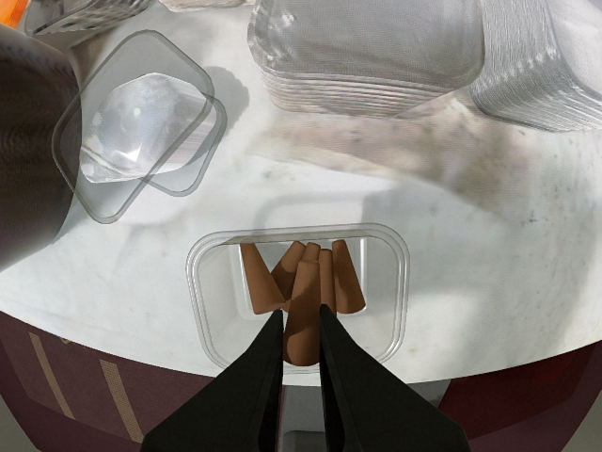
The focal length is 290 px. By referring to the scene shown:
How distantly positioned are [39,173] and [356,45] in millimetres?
168

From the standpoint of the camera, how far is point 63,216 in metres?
0.149

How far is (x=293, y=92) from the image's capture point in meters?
0.103

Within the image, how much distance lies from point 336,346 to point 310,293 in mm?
29

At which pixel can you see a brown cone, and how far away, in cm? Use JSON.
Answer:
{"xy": [307, 317], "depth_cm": 9.9}

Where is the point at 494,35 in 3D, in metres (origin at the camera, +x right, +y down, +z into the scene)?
(0.097, -0.095, 0.098)

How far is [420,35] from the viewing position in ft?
0.254

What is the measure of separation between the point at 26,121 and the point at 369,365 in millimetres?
181

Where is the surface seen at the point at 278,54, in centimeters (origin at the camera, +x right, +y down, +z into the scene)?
(-0.7, -5.4, 7.9)

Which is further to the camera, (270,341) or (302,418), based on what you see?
(302,418)

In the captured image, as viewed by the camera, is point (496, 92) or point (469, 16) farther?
point (496, 92)

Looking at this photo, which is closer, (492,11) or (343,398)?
(343,398)

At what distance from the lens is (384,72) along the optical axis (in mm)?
75

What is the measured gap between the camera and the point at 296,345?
99 millimetres

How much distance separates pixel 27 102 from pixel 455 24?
198mm

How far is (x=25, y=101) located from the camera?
8.8 cm

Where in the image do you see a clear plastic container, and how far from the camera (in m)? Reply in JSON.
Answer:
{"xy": [163, 86], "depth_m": 0.105}

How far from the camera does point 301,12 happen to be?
77 millimetres

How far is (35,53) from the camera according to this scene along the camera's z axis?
9.4cm
